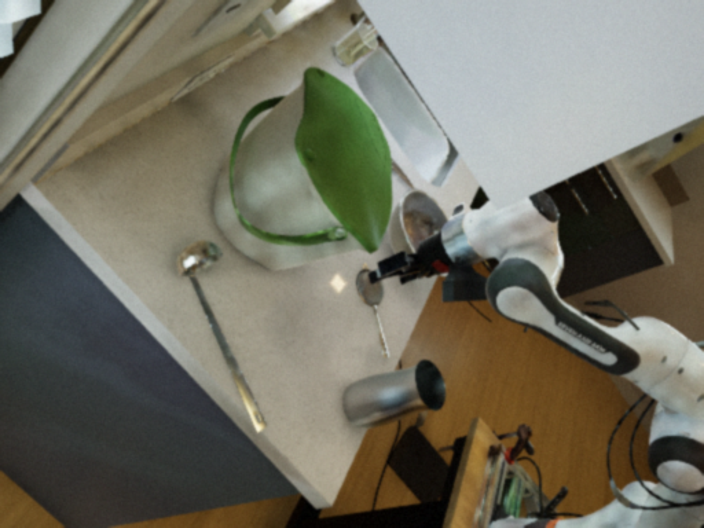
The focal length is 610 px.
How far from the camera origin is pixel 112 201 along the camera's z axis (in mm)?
845

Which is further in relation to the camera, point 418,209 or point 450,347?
point 450,347

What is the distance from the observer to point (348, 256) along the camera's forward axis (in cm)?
118.7

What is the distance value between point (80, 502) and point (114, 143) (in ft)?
2.946

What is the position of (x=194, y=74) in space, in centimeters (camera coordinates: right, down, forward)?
(-23.3, -28.0, 90.5)

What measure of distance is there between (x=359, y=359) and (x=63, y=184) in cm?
56.7

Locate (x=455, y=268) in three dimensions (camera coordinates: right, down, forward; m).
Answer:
(0.176, 0.008, 1.040)

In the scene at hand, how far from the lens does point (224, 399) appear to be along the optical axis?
88.2 cm

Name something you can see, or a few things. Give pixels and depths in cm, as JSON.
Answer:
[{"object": "silver metal container", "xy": [404, 400], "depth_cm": 95.4}, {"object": "metal ladle", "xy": [190, 260], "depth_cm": 84.4}, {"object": "small metal strainer", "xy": [366, 288], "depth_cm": 116.7}]

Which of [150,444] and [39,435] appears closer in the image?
[150,444]

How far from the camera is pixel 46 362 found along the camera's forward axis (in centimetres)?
106.0

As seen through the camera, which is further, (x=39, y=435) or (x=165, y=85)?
(x=39, y=435)

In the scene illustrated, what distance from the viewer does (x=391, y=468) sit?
2.416 metres

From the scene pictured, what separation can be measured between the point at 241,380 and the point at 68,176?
1.203ft

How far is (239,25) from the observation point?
0.931 m

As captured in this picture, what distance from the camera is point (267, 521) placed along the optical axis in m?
1.919

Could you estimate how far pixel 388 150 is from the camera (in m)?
1.002

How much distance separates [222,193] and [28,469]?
0.875 metres
